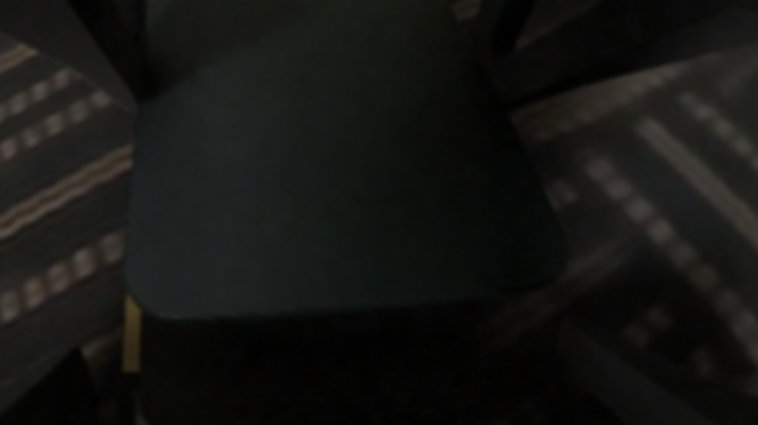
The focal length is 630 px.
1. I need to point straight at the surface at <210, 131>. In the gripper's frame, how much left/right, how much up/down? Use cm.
left: 1.9 cm / up: 3.9 cm
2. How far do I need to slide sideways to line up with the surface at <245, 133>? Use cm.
left: 1.3 cm
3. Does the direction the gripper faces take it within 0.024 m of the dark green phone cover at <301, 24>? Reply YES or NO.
NO
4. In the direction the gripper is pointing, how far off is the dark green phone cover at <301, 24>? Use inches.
2.0 in
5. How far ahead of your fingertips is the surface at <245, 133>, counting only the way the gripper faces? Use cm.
1.7 cm
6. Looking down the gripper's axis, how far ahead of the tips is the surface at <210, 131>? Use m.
0.018 m
